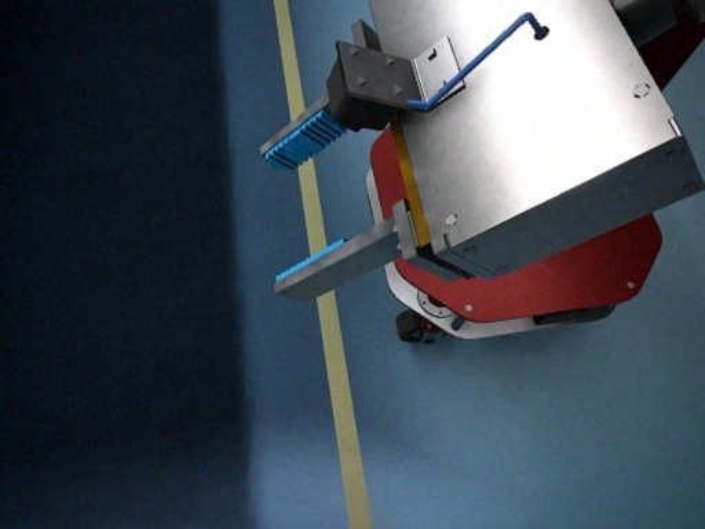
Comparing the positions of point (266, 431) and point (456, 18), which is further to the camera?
point (266, 431)

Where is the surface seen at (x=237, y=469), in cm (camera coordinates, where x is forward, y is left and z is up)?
(105.4, 23.7, -42.2)

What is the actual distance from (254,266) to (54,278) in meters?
0.469

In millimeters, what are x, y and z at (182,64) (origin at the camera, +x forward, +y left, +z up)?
(1556, 517, 610)

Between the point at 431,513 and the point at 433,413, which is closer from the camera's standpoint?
the point at 431,513

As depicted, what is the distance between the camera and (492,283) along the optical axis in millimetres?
924

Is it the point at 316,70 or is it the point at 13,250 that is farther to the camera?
the point at 316,70

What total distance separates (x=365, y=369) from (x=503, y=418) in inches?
12.71

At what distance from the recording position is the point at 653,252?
3.201 ft

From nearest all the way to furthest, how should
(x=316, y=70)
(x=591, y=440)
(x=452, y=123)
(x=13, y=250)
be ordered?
(x=452, y=123)
(x=591, y=440)
(x=13, y=250)
(x=316, y=70)

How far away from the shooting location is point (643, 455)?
1119mm

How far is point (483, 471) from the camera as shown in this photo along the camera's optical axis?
1.083 m

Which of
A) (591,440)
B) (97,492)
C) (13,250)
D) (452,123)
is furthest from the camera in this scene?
(13,250)

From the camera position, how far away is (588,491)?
1.078 m

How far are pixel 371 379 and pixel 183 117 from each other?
0.911 metres

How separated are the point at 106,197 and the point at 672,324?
1467 millimetres

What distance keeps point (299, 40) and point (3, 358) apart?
1.212 m

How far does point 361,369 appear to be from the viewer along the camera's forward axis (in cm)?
116.5

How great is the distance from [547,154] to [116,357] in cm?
116.7

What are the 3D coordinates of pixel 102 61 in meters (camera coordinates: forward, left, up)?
(1.540, 0.753, 0.612)

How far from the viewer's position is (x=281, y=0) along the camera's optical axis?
171.3 centimetres

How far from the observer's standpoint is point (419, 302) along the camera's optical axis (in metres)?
0.994

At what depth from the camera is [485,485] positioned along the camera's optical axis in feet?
3.512
